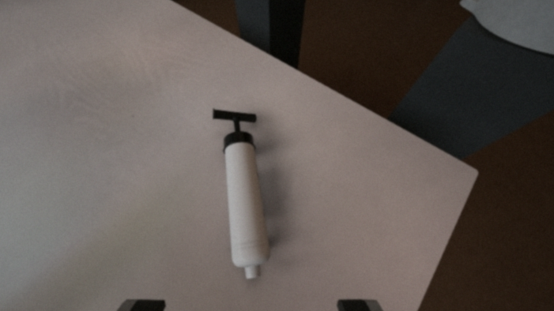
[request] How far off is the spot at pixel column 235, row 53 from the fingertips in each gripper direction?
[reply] Left by 5 cm, up by 18 cm and forward by 33 cm
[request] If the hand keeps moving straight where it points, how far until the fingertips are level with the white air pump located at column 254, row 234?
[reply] 8 cm
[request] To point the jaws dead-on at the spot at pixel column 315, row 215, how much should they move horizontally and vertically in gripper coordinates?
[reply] Right by 6 cm and down by 3 cm
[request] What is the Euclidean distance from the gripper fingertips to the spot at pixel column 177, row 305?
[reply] 14 cm
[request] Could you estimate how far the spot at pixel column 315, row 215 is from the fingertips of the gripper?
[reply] 14 cm
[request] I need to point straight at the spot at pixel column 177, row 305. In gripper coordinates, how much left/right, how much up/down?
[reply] Left by 7 cm and down by 9 cm
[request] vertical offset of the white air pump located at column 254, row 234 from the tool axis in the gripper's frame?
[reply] Down by 3 cm
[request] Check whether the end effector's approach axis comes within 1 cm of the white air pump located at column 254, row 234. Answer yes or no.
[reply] No
